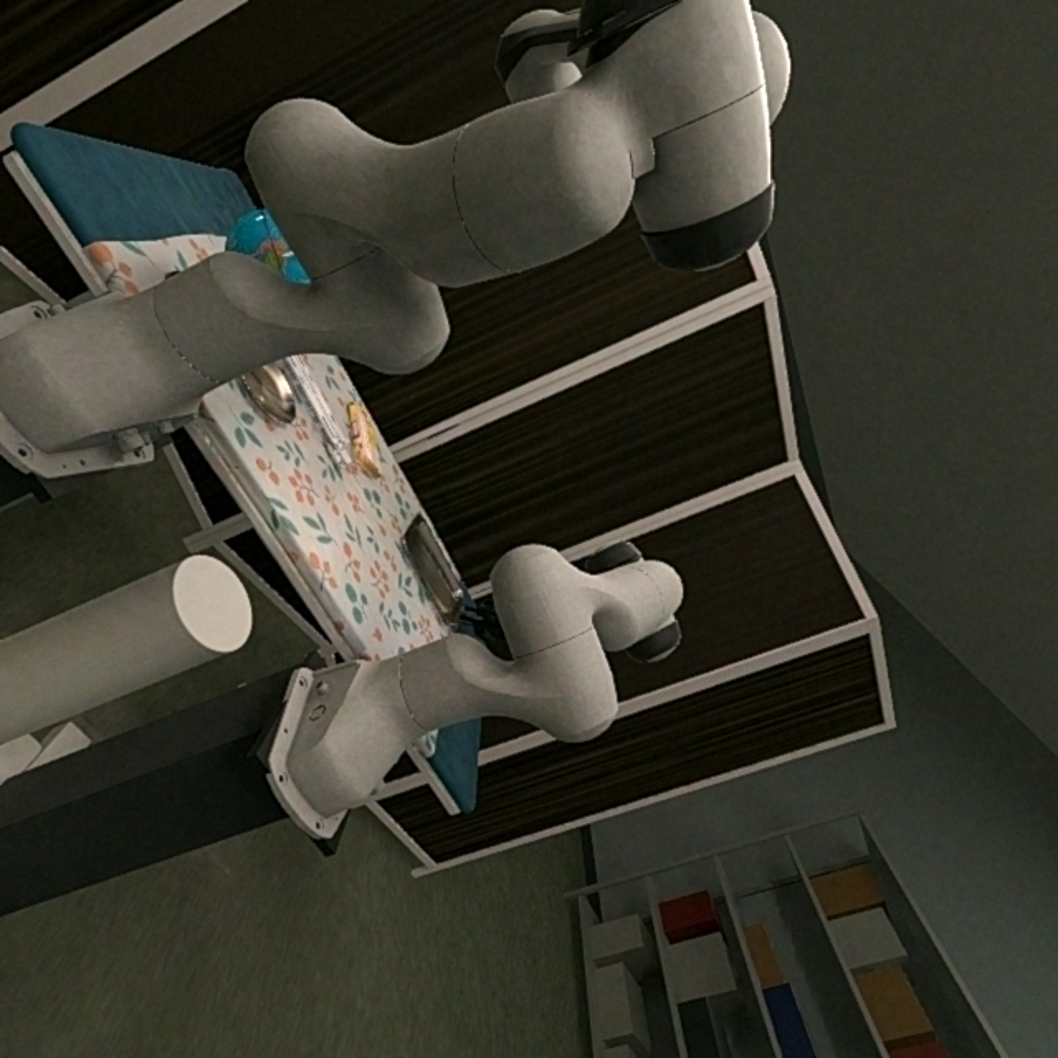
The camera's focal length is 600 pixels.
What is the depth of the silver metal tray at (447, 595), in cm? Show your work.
True size ≈ 26.4 cm
Edges: (409, 526), (459, 619)
Size in pixels = √((459 - 409)² + (619 - 526)²) = 106 px
Depth = focal length · true size / size in pixels = 600 · 26.4 / 106 = 149.4 cm
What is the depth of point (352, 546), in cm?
111.5
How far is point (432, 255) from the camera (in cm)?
48.5
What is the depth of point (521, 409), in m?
1.61
